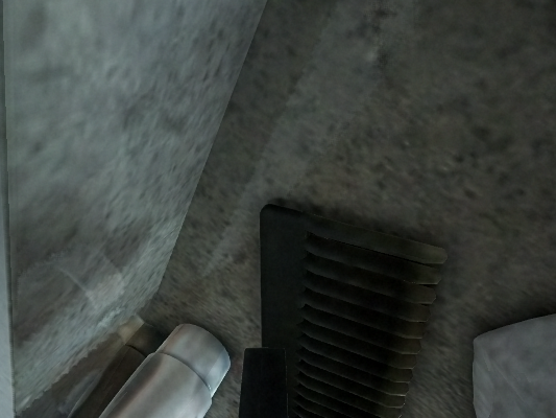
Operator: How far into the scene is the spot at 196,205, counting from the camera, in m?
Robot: Estimated at 0.157 metres.
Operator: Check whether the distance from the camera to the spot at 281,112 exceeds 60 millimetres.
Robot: Yes
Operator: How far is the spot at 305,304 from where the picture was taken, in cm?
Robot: Close to 15.3 centimetres.
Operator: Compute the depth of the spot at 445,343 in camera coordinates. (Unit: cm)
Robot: Approximately 13.9 centimetres.
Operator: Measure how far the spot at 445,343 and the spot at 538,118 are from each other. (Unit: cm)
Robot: Just about 8.2 centimetres.
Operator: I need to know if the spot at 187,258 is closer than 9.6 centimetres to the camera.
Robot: No
